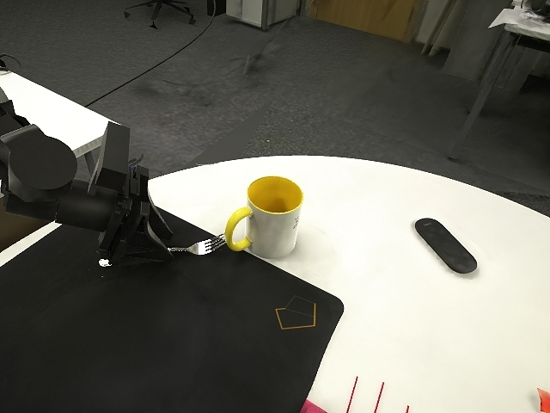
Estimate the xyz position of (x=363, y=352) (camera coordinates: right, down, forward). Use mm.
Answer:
(112, 184, 476)

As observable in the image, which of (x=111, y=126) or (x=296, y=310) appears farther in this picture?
(x=296, y=310)

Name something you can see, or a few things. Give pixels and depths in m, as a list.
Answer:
- silver fork (197,249): 0.566 m
- black rounded gadget (434,228): 0.639 m

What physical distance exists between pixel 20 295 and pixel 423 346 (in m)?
0.525

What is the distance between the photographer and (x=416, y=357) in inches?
18.78

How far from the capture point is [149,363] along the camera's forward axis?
43.9cm

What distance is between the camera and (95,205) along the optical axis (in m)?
0.444

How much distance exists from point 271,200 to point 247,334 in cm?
20.9

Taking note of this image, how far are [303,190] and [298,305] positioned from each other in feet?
0.806

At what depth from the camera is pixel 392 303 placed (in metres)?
0.533

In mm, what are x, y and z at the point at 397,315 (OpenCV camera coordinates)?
(169, 150, 519)

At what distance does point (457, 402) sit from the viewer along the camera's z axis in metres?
0.441

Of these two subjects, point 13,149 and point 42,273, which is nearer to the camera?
point 13,149

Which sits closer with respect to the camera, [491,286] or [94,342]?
[94,342]

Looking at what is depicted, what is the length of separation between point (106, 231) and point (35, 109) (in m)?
0.483

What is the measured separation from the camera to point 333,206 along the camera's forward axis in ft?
2.198

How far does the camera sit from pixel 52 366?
0.427 metres

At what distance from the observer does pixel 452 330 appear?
51.0 cm
